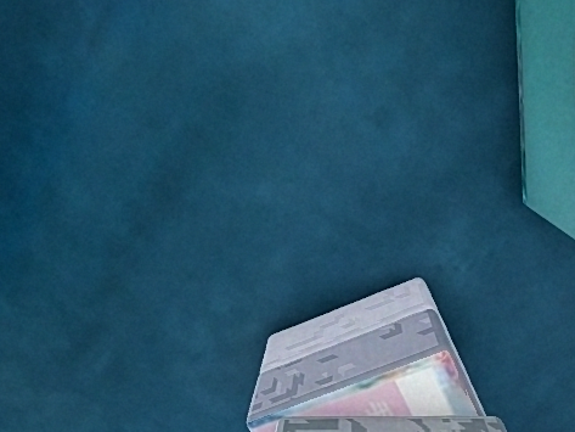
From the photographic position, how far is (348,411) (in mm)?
139

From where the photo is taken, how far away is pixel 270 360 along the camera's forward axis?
17.4cm

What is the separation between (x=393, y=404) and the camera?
137 mm

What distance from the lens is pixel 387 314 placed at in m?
0.16

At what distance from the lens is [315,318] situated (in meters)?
0.19

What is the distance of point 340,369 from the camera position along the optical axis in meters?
0.15

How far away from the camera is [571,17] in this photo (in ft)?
0.37

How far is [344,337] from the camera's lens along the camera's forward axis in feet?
0.54

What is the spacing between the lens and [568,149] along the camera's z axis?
0.405ft
